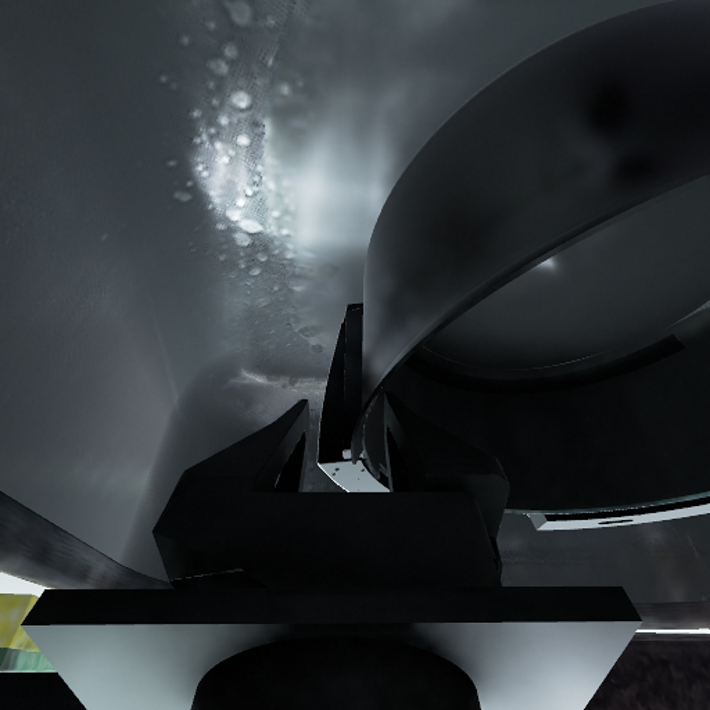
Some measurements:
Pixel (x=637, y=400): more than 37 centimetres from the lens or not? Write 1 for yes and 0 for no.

0

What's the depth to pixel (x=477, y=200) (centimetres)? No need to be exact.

11 centimetres.

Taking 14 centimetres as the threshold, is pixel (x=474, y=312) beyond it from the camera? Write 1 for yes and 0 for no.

1

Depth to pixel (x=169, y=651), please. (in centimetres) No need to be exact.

7 centimetres.

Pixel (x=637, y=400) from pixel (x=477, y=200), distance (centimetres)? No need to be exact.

22 centimetres.

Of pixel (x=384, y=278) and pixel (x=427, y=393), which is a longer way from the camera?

Pixel (x=427, y=393).

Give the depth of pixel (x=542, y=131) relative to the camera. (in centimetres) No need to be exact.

10 centimetres.

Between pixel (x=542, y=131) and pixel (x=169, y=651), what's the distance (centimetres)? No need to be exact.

14 centimetres.

